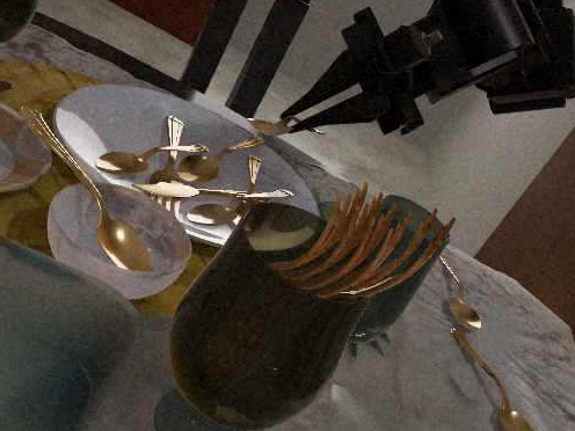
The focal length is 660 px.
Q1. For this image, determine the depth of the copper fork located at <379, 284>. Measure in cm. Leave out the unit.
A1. 32.2

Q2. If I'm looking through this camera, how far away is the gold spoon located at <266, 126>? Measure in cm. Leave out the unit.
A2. 49.4

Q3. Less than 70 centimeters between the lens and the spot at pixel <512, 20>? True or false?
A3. true

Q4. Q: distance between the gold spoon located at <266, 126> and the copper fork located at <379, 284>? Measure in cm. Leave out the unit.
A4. 20.9

